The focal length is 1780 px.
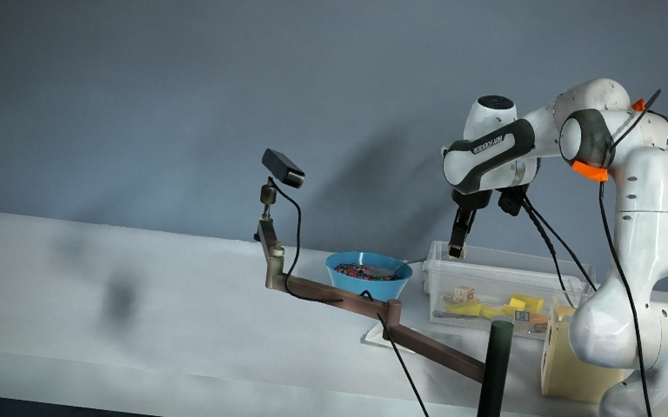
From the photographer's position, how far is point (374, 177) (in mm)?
3773

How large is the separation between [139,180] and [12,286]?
1.581 feet

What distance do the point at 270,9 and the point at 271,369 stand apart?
2.842 ft

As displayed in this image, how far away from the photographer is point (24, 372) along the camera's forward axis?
10.173 feet

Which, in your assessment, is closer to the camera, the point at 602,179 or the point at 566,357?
the point at 602,179

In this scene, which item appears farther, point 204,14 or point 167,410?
point 204,14

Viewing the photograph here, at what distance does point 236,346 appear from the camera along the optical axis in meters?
3.245

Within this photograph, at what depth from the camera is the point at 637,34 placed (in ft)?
12.044

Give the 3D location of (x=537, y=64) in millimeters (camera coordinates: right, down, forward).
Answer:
(422, -299, 3694)

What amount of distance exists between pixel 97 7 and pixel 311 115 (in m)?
0.497

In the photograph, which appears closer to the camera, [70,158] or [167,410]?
[167,410]

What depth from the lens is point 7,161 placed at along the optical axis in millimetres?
3779

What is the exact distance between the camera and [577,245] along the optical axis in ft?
12.493

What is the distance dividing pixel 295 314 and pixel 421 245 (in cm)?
47.5

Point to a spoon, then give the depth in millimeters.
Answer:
(380,274), 3581 millimeters

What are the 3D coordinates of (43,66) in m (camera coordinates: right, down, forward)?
(-0.606, -0.297, 3.717)

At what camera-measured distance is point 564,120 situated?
3022 mm

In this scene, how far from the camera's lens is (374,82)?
3.712 meters
